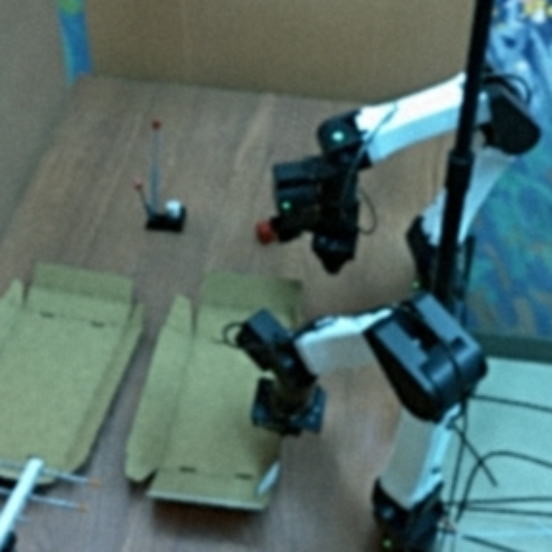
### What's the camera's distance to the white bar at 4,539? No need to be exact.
1.4 meters

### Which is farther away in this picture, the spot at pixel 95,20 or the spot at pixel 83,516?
the spot at pixel 95,20

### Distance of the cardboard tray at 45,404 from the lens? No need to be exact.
1.8 meters

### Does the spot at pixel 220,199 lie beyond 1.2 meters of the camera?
yes

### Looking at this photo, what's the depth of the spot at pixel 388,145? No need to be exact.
1.6 meters

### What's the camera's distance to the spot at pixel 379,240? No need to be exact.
2.1 meters

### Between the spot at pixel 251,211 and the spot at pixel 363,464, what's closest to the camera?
the spot at pixel 363,464

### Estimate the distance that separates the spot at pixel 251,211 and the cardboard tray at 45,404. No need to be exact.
0.5 meters

